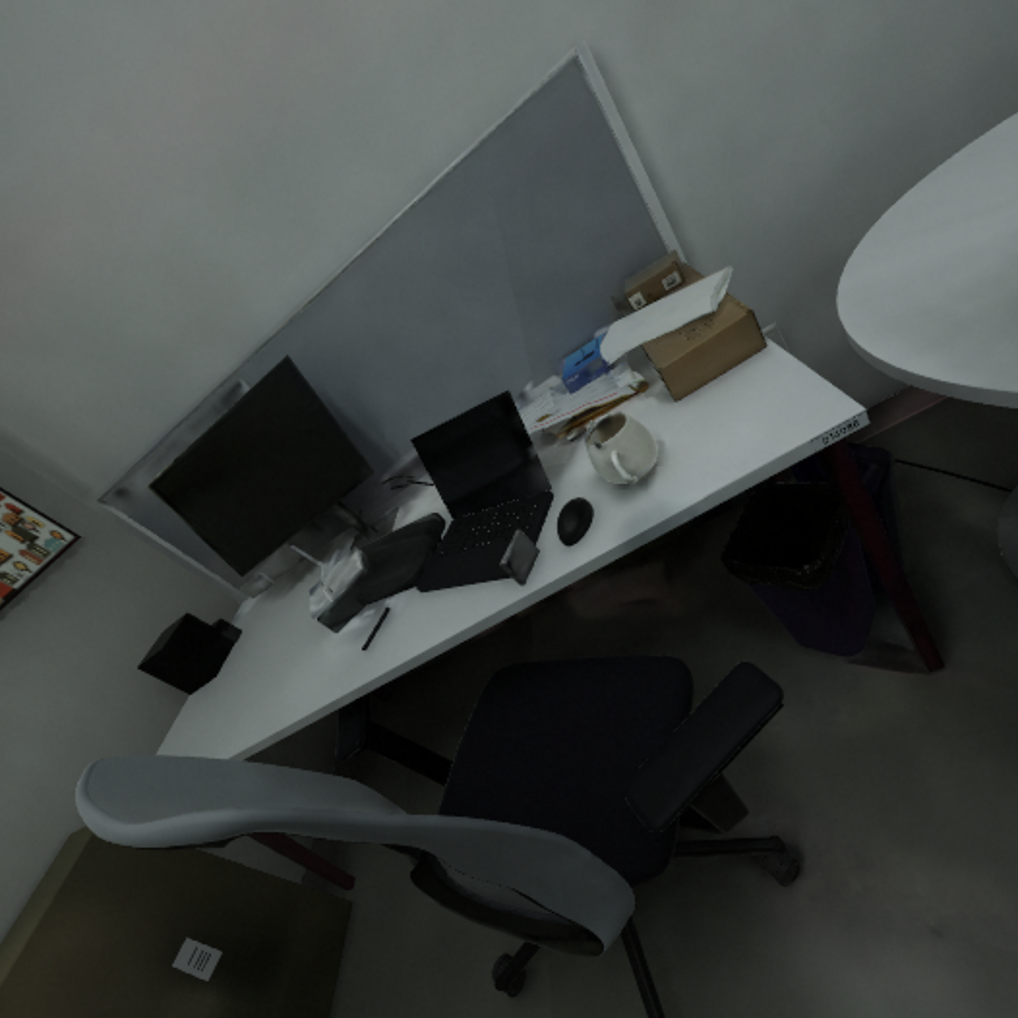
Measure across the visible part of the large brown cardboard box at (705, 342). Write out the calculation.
True span ~ 11.8 cm
Opposite edges: (693, 322), (724, 373)
Span in the image = sqrt((724 - 693)**2 + (373 - 322)**2) = 60 px
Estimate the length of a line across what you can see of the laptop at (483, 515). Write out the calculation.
True span ~ 36.1 cm
Opposite edges: (479, 404), (486, 582)
Span in the image = sqrt((486 - 479)**2 + (582 - 404)**2) = 178 px
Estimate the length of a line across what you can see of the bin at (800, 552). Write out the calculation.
True span ~ 42.4 cm
Opposite edges: (749, 496), (872, 623)
Span in the image = sqrt((872 - 749)**2 + (623 - 496)**2) = 177 px
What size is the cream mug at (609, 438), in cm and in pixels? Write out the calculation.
True span ~ 13.6 cm
Opposite edges: (591, 420), (645, 473)
Span in the image = sqrt((645 - 591)**2 + (473 - 420)**2) = 76 px
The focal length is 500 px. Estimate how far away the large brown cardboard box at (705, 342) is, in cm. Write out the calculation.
Depth = focal length * true span / span in the image = 500 * 11.8 / 60 = 98.3 cm
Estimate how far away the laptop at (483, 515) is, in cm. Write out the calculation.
Depth = focal length * true span / span in the image = 500 * 36.1 / 178 = 101.4 cm
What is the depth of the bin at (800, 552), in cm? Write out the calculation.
Depth = focal length * true span / span in the image = 500 * 42.4 / 177 = 119.8 cm
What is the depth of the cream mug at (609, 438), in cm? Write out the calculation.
Depth = focal length * true span / span in the image = 500 * 13.6 / 76 = 89.5 cm
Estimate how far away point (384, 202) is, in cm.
117.0
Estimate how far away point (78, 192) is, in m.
1.143
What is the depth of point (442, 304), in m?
1.266
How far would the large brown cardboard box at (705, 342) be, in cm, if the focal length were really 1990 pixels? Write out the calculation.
Depth = focal length * true span / span in the image = 1990 * 11.8 / 60 = 391.4 cm
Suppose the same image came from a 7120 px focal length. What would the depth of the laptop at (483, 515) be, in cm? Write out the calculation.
Depth = focal length * true span / span in the image = 7120 * 36.1 / 178 = 1444.0 cm
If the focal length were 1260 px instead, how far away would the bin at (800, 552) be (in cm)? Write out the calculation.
Depth = focal length * true span / span in the image = 1260 * 42.4 / 177 = 301.8 cm
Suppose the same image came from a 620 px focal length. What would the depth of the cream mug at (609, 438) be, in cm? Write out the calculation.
Depth = focal length * true span / span in the image = 620 * 13.6 / 76 = 110.9 cm
